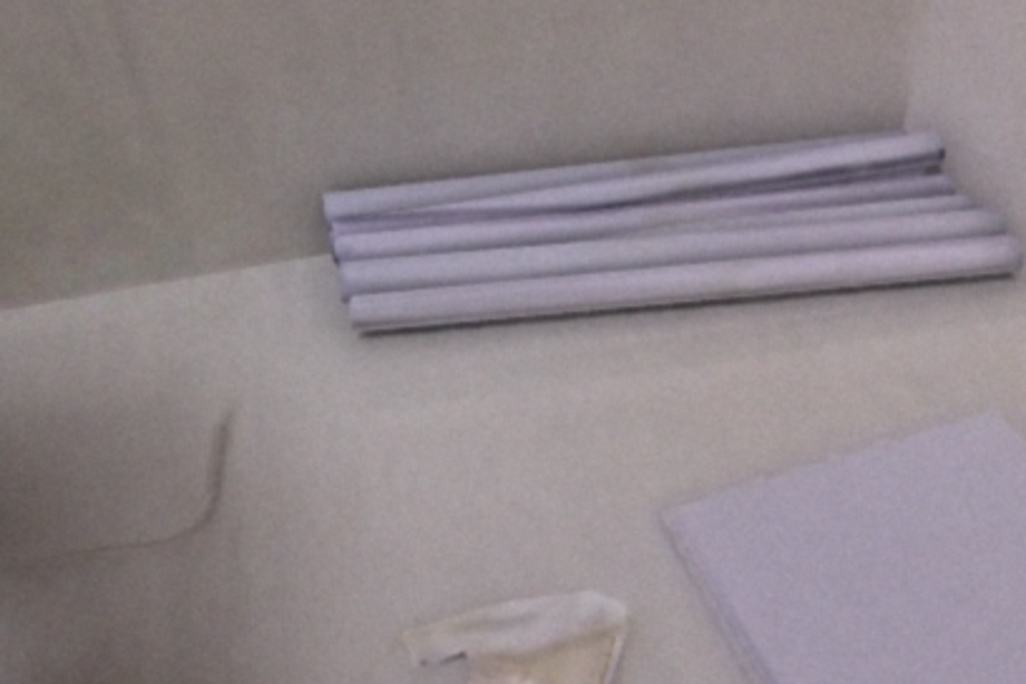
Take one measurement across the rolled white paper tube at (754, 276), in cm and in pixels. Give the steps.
Real size ≈ 20.9 cm
Endpoints: (349, 314), (1023, 251)
Size in the image = √((1023 − 349)² + (314 − 251)²) = 677 px
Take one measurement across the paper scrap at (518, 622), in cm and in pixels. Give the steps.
Real size ≈ 5.2 cm
Endpoints: (407, 646), (618, 601)
Size in the image = √((618 − 407)² + (646 − 601)²) = 216 px
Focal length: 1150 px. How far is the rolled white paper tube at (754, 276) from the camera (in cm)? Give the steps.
Depth = focal length × real size ÷ size in the image = 1150 × 20.9 ÷ 677 = 35.5 cm
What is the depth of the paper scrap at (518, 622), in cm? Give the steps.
Depth = focal length × real size ÷ size in the image = 1150 × 5.2 ÷ 216 = 27.7 cm
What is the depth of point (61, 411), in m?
0.355
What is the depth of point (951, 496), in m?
0.293
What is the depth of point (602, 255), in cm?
36.4
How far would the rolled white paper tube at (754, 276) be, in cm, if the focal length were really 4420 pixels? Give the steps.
Depth = focal length × real size ÷ size in the image = 4420 × 20.9 ÷ 677 = 136.5 cm
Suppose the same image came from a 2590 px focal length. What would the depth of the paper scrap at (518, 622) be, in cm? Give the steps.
Depth = focal length × real size ÷ size in the image = 2590 × 5.2 ÷ 216 = 62.4 cm
